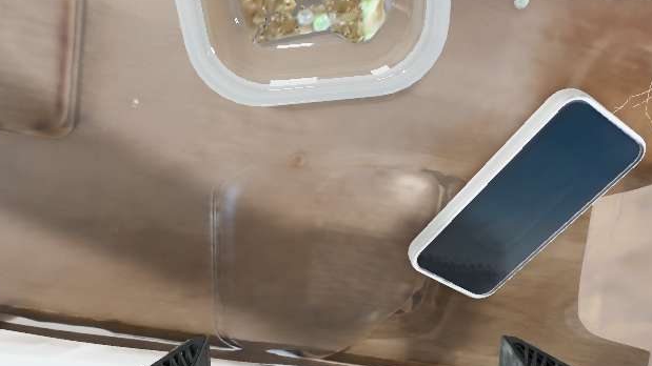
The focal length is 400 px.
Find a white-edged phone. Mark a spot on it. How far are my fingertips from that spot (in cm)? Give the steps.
Where the fingertips would meet: at (335, 332), depth: about 15.6 cm
White-edged phone: at (573, 173), depth: about 25.9 cm
Ahead = object depth - fingertip depth = 25.9 - 15.6 = 10.3 cm
Right of the fingertips: about 15.9 cm
Down from the fingertips: about -5.0 cm
Straight-line distance = sqrt(ahead^2 + right^2 + down^2) = sqrt(10.3^2 + 15.9^2 + (-5.0)^2) = 19.6 cm
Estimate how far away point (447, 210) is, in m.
0.271
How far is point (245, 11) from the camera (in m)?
0.202
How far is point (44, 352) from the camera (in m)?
0.255
